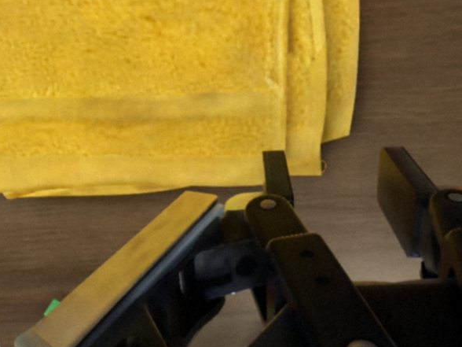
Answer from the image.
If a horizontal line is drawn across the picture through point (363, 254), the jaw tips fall above it.
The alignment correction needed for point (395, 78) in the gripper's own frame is 3.9 cm to the right and 1.8 cm up.
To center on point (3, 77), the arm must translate left.
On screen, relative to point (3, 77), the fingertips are lower.
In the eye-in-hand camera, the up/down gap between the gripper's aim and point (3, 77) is 2.2 cm up.
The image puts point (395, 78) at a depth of 22.2 cm.
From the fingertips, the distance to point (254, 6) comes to 7.4 cm.
